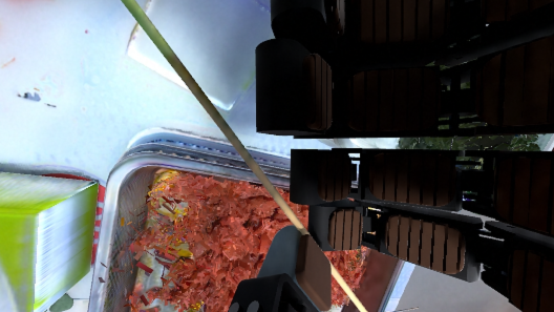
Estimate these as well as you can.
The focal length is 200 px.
* **estimated 3D distance, the surface at (x=200, y=250) to the bamboo skewer near (x=200, y=95):** 20.7 centimeters.
* **the bamboo skewer near (x=200, y=95) distance from viewpoint:** 5.4 centimeters.
* **viewer distance to the surface at (x=175, y=172):** 19.9 centimeters.
* **more distant of the surface at (x=85, y=205) / the surface at (x=302, y=251):** The surface at (x=85, y=205).
